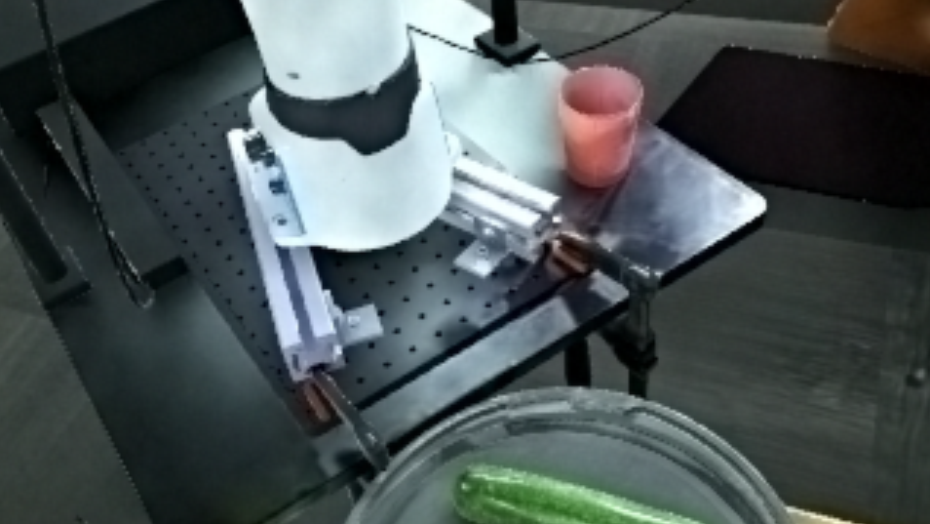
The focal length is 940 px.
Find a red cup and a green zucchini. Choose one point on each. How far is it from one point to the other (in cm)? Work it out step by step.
Red cup: at (598, 121), depth ≈ 82.3 cm
Green zucchini: at (574, 513), depth ≈ 62.4 cm
Difference in the image plane ≈ 30.3 cm
Depth difference = 82.3 − 62.4 = 19.9 cm
Distance = √(difference in the image plane² + depth difference²) = √(30.3² + 19.9²) = 36.3 cm
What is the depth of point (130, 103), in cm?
110.3
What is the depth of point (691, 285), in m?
1.783
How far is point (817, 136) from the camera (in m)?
1.994
